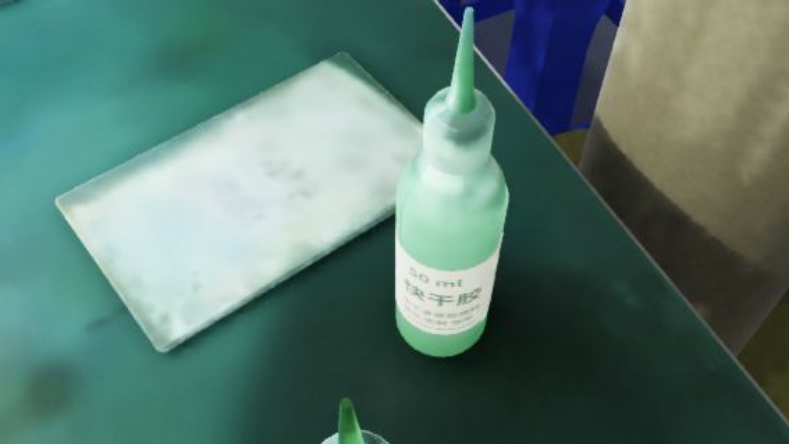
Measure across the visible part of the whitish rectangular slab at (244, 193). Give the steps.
Real size ≈ 15.2 cm
Edges: (107, 277), (397, 101)
Size in pixels = √((397 - 107)² + (277 - 101)²) = 339 px
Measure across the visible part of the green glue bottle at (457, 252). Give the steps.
Real size ≈ 3.4 cm
Edges: (395, 250), (499, 254)
Size in pixels = √((499 - 395)² + (254 - 250)²) = 104 px
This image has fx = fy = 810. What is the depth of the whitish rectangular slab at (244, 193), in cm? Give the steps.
Depth = focal length × real size / size in pixels = 810 × 15.2 / 339 = 36.3 cm
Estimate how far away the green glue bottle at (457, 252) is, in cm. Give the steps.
Depth = focal length × real size / size in pixels = 810 × 3.4 / 104 = 26.5 cm
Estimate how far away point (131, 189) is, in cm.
35.0
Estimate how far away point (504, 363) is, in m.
0.310
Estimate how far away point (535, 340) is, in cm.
31.5
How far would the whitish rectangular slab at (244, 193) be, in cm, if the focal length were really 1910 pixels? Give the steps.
Depth = focal length × real size / size in pixels = 1910 × 15.2 / 339 = 85.6 cm
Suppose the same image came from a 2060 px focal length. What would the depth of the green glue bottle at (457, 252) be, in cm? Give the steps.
Depth = focal length × real size / size in pixels = 2060 × 3.4 / 104 = 67.3 cm
